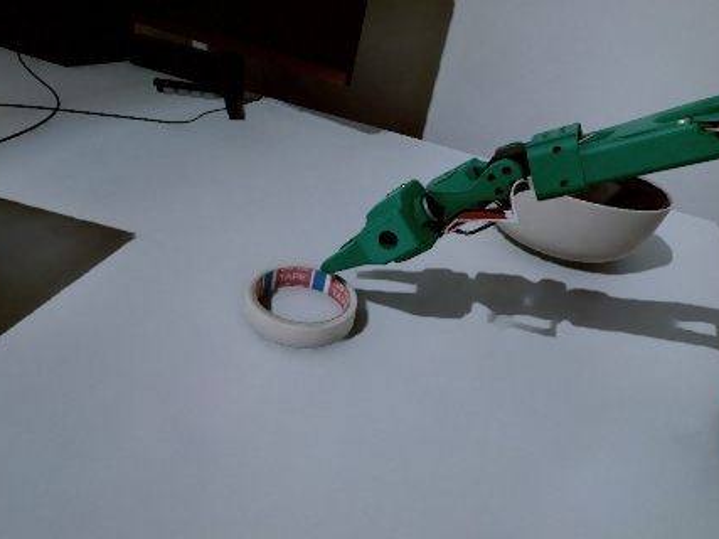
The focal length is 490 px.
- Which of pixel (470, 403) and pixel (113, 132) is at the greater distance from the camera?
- pixel (113, 132)
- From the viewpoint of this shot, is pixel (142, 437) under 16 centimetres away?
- no
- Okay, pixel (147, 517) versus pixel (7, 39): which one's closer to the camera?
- pixel (147, 517)
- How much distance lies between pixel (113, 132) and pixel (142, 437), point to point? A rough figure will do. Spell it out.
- fifty-five centimetres
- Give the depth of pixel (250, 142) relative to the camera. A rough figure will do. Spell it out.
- seventy-five centimetres
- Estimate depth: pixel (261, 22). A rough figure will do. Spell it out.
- eighty-two centimetres
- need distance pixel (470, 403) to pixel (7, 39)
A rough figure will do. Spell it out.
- one hundred sixteen centimetres
